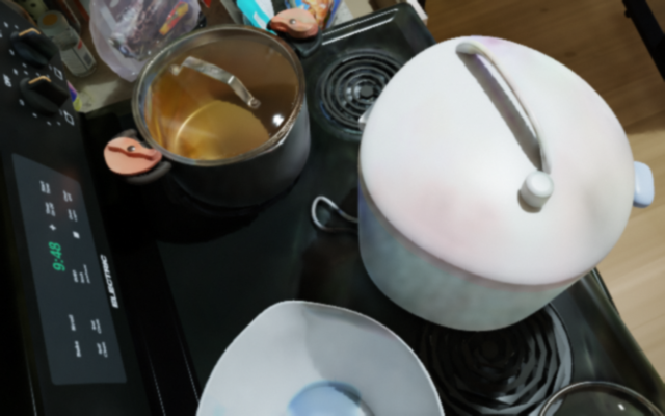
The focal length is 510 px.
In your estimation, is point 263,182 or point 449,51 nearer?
point 449,51

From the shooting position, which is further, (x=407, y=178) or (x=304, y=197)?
(x=304, y=197)

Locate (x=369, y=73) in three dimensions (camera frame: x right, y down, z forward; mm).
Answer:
(61, -222, 840)

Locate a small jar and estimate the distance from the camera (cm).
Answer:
(74,53), 87.4 cm

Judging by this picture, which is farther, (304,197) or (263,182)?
(304,197)

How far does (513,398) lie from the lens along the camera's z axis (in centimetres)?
62.9

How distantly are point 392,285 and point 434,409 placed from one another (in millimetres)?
146

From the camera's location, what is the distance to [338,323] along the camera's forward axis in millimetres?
569

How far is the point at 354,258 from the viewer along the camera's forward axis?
72.0 centimetres

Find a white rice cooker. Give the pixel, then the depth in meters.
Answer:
(470,226), 0.455 meters

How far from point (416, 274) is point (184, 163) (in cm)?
30.9

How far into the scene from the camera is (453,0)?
2119mm

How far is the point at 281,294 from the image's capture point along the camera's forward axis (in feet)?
2.303

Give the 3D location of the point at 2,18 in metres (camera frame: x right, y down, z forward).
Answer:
(-0.390, -0.224, 0.603)

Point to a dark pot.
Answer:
[225, 186]

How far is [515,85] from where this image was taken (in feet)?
1.558

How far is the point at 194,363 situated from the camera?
0.668 metres

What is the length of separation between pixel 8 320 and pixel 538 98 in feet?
1.690

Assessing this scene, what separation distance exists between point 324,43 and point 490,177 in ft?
1.682

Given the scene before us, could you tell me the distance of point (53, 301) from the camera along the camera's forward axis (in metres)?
0.451
